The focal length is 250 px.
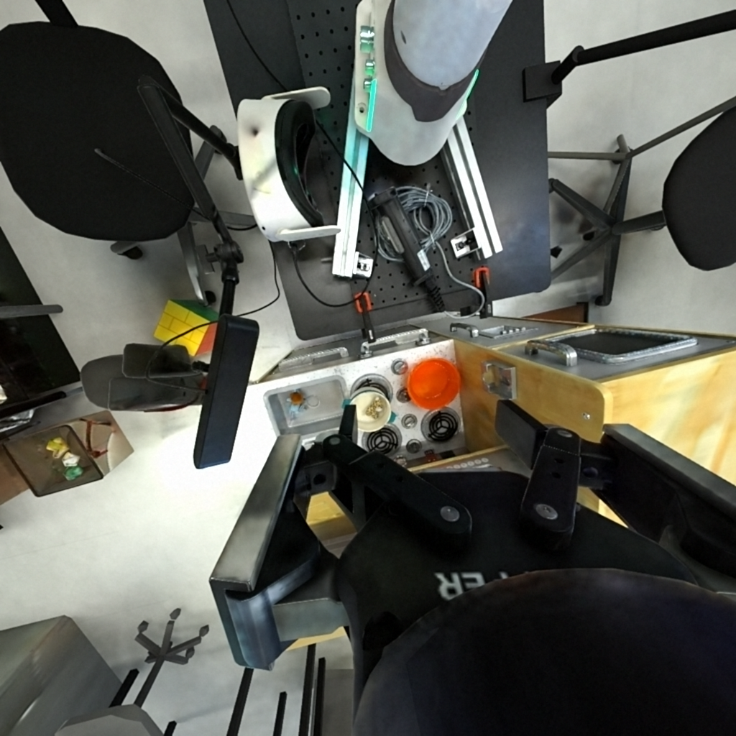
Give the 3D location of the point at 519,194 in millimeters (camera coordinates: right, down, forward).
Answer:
(316, -363, 520)

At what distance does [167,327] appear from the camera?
103.9 cm

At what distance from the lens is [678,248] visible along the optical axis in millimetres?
858

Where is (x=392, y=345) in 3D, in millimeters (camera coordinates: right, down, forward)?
(87, -81, 894)

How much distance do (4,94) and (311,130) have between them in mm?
834

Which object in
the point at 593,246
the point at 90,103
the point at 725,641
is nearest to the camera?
the point at 725,641

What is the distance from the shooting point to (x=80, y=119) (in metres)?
0.599

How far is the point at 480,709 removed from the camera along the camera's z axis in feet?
0.088

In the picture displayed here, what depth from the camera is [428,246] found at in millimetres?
507

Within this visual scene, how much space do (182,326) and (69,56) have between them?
0.725m

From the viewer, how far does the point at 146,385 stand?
40.97 inches

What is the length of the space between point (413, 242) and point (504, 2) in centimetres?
26.6

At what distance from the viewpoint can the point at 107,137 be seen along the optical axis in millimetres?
612

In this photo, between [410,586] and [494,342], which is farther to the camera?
[494,342]

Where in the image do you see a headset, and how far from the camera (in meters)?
[268, 156], 0.333 meters

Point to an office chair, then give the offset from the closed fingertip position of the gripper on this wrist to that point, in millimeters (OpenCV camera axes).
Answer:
(707, 186), offset (1017, -588, 605)

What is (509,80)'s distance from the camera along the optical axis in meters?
0.470

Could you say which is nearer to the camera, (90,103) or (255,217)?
(255,217)

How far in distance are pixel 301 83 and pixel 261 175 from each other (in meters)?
0.271

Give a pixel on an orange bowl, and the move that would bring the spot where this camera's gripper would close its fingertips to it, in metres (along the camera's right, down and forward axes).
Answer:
[433,388], offset (0.166, 0.039, 0.607)
